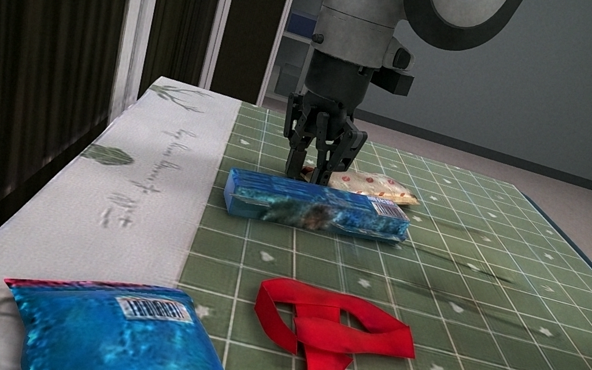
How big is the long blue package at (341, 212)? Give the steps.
Actual size ≈ 21.3 cm
Edge pixels: (224, 189), (408, 226)
Size in pixels = sqrt((408 - 224)^2 + (226 - 189)^2) = 188 px
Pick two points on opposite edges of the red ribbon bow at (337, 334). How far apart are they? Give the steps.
Actual size ≈ 13.4 cm
Edge pixels: (255, 312), (415, 355)
Size in pixels = sqrt((415 - 255)^2 + (355 - 312)^2) = 166 px
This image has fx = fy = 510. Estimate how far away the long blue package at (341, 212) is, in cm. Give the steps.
Depth = focal length * actual size / size in pixels = 510 * 21.3 / 188 = 57.8 cm
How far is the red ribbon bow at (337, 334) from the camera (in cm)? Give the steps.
Depth = focal length * actual size / size in pixels = 510 * 13.4 / 166 = 41.2 cm
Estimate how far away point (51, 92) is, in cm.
83.7
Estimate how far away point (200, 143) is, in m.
0.698
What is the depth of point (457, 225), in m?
0.719
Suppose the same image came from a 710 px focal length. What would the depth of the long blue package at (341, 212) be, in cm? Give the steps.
Depth = focal length * actual size / size in pixels = 710 * 21.3 / 188 = 80.4 cm
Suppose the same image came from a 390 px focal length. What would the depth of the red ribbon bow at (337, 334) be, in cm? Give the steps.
Depth = focal length * actual size / size in pixels = 390 * 13.4 / 166 = 31.5 cm
